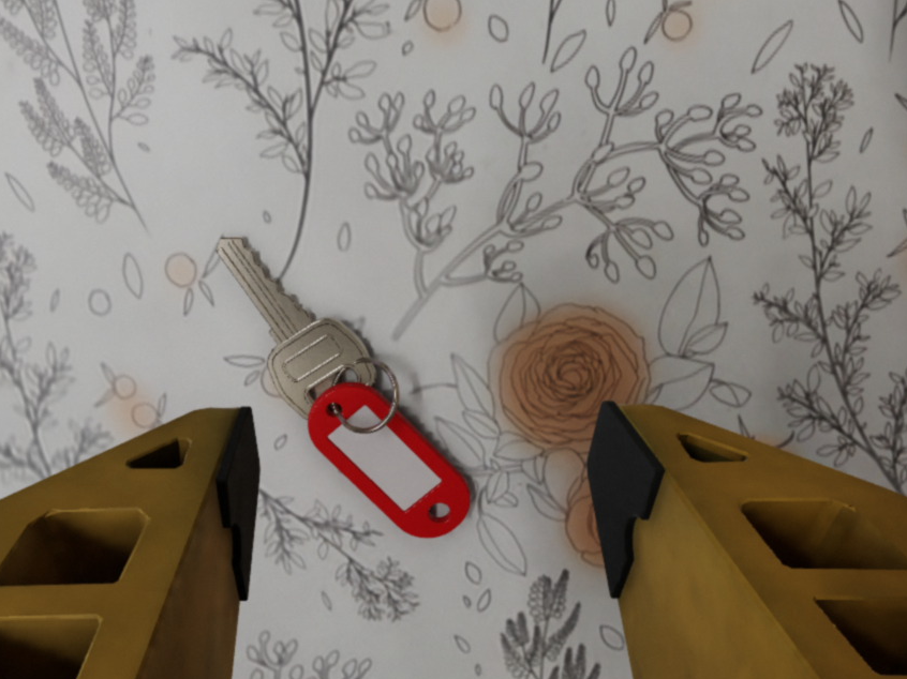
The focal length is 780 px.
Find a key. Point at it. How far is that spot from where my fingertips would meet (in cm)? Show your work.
Where the fingertips would meet: pixel (430, 429), depth ≈ 9.7 cm
Key: pixel (370, 419), depth ≈ 19.5 cm
Ahead = object depth − fingertip depth = 19.5 − 9.7 = 9.8 cm
Right of the fingertips ≈ -0.8 cm
Down from the fingertips ≈ 2.1 cm
Straight-line distance = √(ahead² + right² + down²) = √(9.8² + (-0.8)² + 2.1²) = 10.1 cm
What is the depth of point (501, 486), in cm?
20.3
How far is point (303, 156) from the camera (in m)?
0.188
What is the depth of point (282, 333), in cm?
19.3
